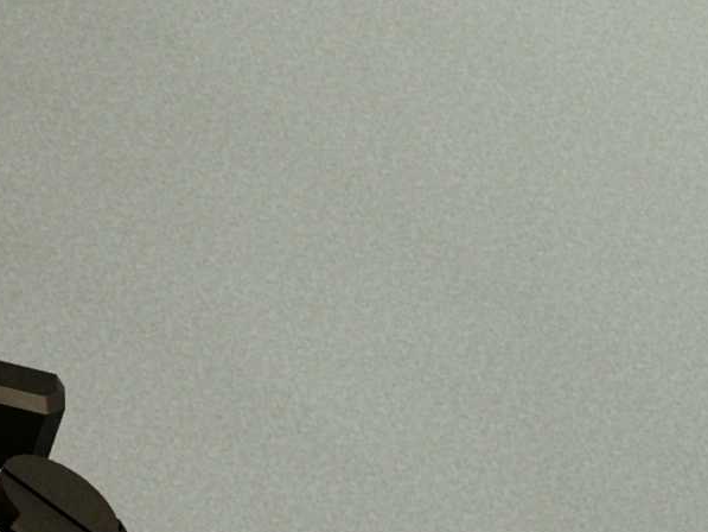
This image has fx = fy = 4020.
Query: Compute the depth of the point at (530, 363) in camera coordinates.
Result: 2.52m
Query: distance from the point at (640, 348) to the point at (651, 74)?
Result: 0.20m
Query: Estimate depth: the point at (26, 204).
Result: 2.47m
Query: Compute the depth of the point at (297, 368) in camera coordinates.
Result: 2.47m
